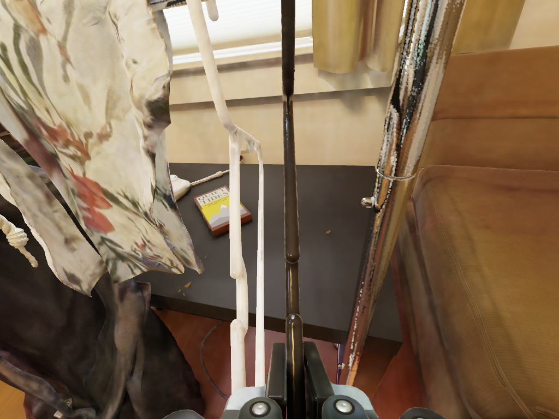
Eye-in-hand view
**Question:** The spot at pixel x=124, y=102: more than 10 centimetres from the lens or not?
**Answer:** Yes

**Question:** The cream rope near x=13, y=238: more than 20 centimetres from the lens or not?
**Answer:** Yes

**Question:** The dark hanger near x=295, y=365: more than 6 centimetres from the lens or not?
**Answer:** Yes

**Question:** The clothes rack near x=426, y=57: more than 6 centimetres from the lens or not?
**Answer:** Yes

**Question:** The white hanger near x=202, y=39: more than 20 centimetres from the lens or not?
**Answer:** No

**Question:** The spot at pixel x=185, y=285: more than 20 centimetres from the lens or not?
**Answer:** Yes

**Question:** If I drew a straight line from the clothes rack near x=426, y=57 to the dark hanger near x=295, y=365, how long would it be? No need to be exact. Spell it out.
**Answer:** Fifteen centimetres

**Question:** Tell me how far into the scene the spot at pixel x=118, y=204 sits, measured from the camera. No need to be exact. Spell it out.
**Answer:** Twenty-four centimetres

